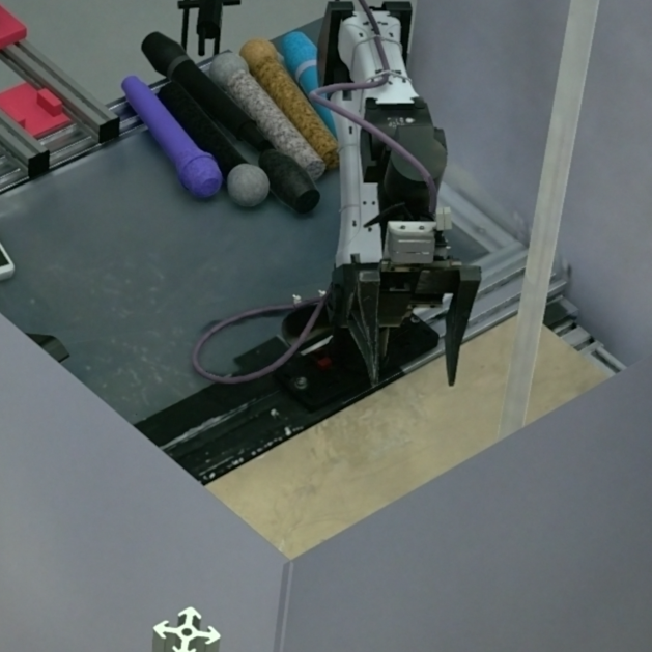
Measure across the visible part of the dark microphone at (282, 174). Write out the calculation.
Physical size ≈ 9.4 cm
Endpoints: (262, 154), (315, 207)
Size in the image = sqrt((315 - 262)^2 + (207 - 154)^2) = 75 px
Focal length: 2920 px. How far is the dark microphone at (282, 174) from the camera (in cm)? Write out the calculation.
Depth = focal length * physical size / size in the image = 2920 * 9.4 / 75 = 366.0 cm
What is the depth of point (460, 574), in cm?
198.0
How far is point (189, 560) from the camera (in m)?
1.91
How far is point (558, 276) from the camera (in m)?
3.46
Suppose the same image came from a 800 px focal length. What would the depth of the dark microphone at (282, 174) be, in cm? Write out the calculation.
Depth = focal length * physical size / size in the image = 800 * 9.4 / 75 = 100.3 cm
